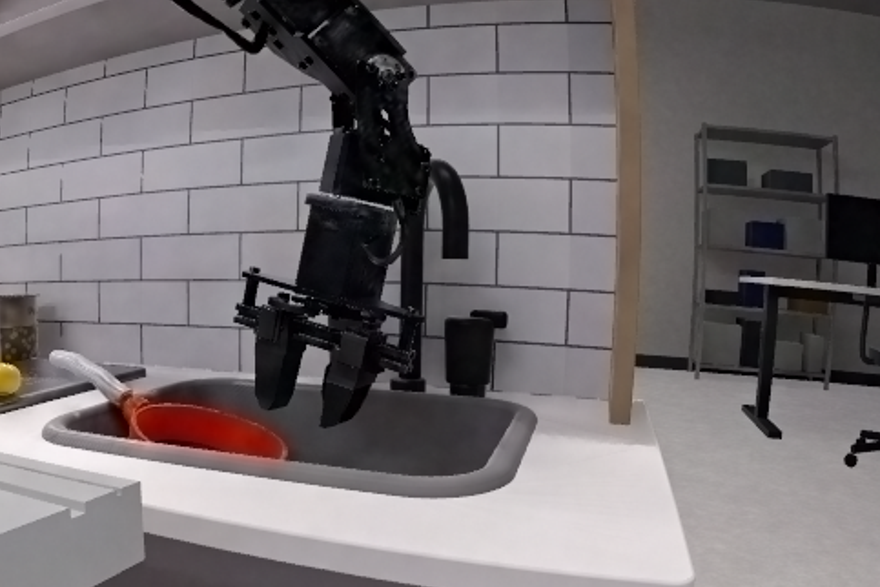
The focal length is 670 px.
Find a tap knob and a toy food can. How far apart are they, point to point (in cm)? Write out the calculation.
Tap knob: pixel (461, 352), depth ≈ 40.9 cm
Toy food can: pixel (13, 338), depth ≈ 52.7 cm
Difference in the image plane ≈ 35.9 cm
Depth difference = 52.7 - 40.9 = 11.8 cm
Distance = sqrt(difference in the image plane^2 + depth difference^2) = sqrt(35.9^2 + 11.8^2) = 37.8 cm
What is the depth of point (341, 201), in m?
0.298
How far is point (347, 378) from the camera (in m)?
0.318
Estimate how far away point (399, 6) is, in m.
0.428
